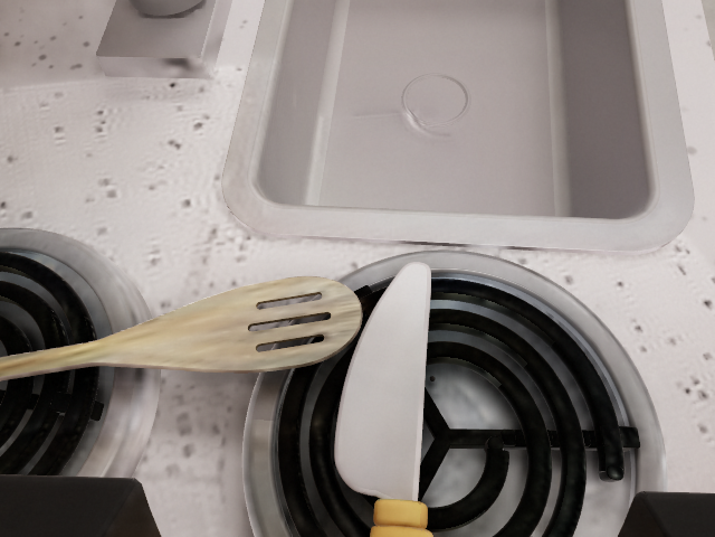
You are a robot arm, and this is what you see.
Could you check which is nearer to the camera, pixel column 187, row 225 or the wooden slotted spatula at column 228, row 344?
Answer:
Should be the wooden slotted spatula at column 228, row 344.
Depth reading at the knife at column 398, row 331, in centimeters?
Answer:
Estimated at 18.1 centimeters.
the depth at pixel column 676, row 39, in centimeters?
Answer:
Roughly 25.5 centimeters.
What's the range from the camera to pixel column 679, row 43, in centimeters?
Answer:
Around 25.4 centimeters.
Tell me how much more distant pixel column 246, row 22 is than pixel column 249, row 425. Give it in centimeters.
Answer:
About 9.6 centimeters further away.
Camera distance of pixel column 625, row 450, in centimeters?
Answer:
17.3 centimeters or so.
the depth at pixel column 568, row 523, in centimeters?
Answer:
It's roughly 15.9 centimeters from the lens.
